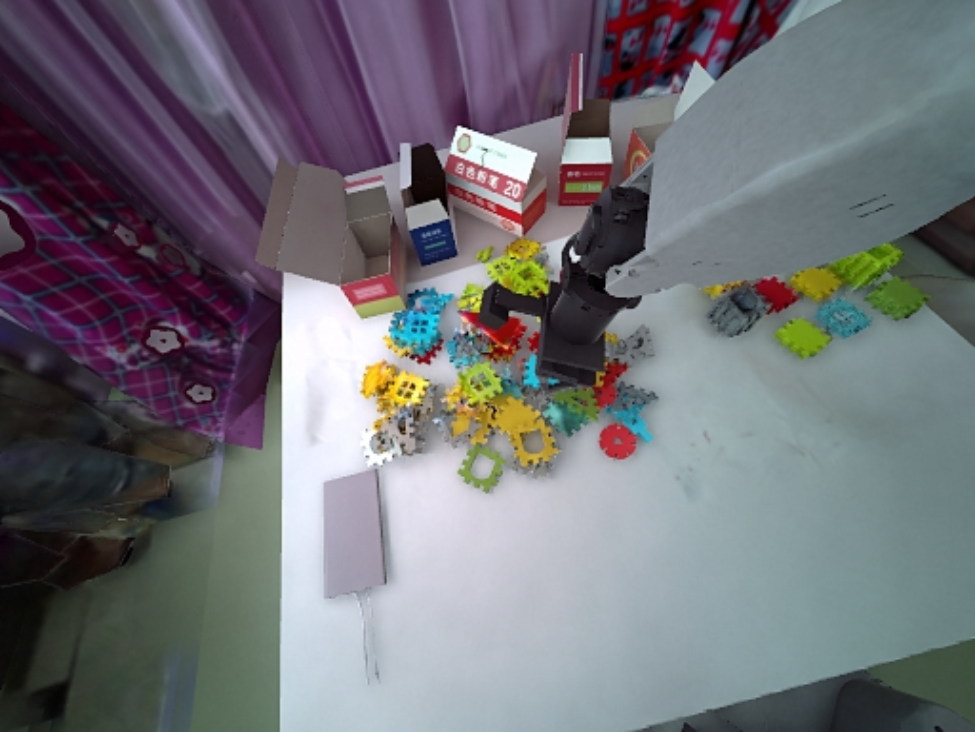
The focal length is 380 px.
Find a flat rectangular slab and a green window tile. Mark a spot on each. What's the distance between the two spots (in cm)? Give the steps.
Flat rectangular slab: pixel (364, 538), depth ~ 44.7 cm
Green window tile: pixel (480, 393), depth ~ 48.9 cm
Offset across the image ~ 21.6 cm
Depth offset = 48.9 - 44.7 = 4.2 cm
Total distance = sqrt(offset across the image**2 + depth offset**2) = sqrt(21.6**2 + 4.2**2) = 22.0 cm
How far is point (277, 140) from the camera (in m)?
0.690
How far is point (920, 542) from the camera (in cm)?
39.0
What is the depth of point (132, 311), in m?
0.747
